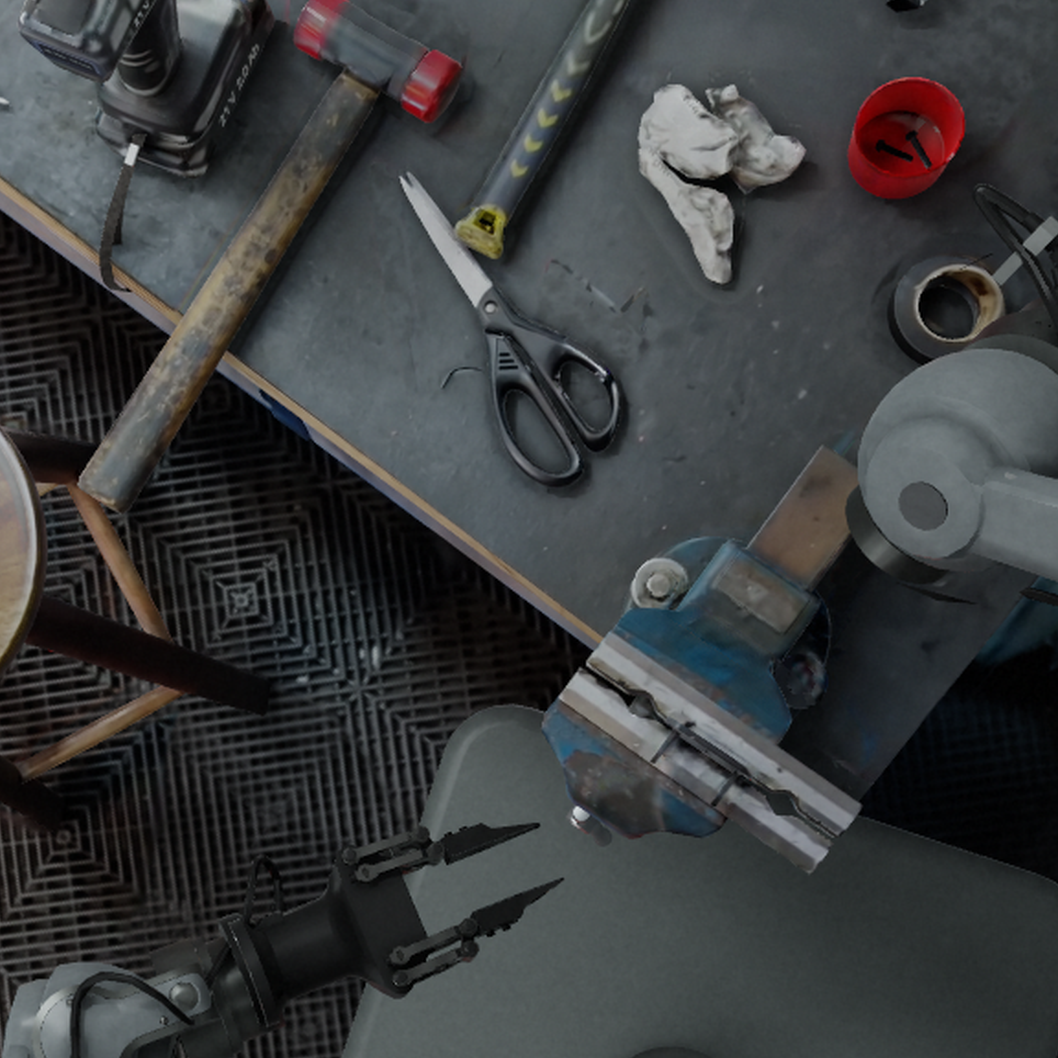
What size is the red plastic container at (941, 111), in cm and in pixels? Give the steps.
Physical span ≈ 6.6 cm
Edges: (867, 190), (938, 84)
Span in the image = √((938 − 867)² + (190 − 84)²) = 128 px
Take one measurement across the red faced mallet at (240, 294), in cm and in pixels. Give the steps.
Physical span ≈ 31.2 cm
Edges: (118, 512), (391, 29)
Span in the image = √((391 − 118)² + (512 − 29)²) = 555 px
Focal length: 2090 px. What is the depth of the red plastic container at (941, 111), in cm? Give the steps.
Depth = focal length × physical span ÷ span in the image = 2090 × 6.6 ÷ 128 = 107.8 cm
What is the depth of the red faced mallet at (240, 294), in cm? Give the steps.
Depth = focal length × physical span ÷ span in the image = 2090 × 31.2 ÷ 555 = 117.5 cm
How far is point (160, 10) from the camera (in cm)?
108.3
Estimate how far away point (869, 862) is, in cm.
177.5
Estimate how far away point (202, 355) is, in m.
1.191
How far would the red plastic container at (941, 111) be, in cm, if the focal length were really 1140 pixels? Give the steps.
Depth = focal length × physical span ÷ span in the image = 1140 × 6.6 ÷ 128 = 58.8 cm
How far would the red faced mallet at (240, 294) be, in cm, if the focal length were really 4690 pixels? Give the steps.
Depth = focal length × physical span ÷ span in the image = 4690 × 31.2 ÷ 555 = 263.7 cm
